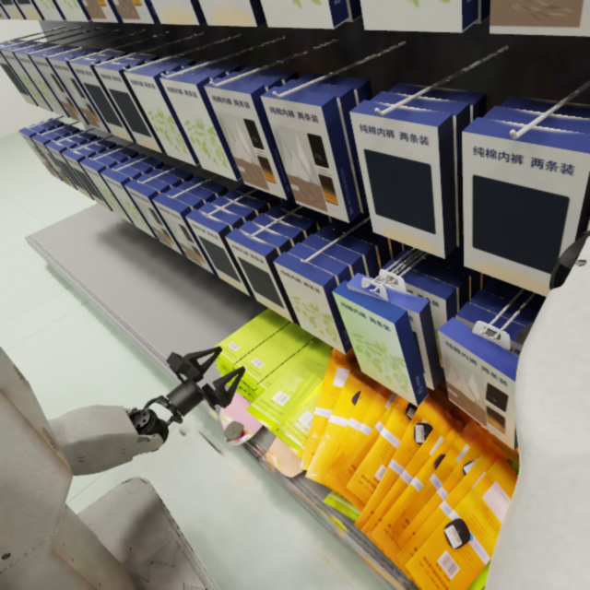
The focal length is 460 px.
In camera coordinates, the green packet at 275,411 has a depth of 1.01 meters.
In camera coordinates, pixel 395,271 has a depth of 0.76 meters.
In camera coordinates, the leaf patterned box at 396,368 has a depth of 0.76 meters.
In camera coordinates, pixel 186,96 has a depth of 0.84 meters.
